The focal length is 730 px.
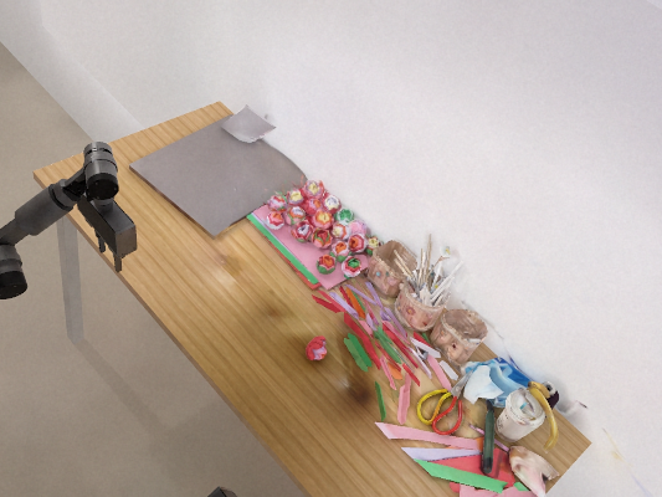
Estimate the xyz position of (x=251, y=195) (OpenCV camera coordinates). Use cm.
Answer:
(-21.4, -14.2, 195.7)

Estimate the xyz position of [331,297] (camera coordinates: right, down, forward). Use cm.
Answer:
(0.0, 12.2, 180.3)

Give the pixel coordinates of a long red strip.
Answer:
[348, 322]

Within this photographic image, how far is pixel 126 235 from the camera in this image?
4.617 feet

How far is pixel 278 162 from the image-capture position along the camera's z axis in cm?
206.7

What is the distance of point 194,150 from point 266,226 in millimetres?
325

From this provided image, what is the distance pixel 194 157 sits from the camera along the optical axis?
6.582 feet

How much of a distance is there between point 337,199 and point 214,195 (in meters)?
0.330

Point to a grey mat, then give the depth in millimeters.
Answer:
(200,174), 1967 millimeters

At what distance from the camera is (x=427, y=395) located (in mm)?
1665

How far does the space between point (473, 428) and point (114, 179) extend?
3.123ft

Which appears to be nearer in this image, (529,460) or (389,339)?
(529,460)

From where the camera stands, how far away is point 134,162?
1.945m

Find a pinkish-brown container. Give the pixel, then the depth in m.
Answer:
(455, 324), 1.789 m

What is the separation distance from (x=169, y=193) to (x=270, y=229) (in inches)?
11.03

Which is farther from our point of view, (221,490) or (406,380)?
(406,380)

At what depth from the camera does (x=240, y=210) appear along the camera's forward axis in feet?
6.273

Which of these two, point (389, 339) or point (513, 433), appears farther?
point (389, 339)

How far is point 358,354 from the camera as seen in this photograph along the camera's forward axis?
5.604 feet

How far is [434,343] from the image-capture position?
1.769 meters
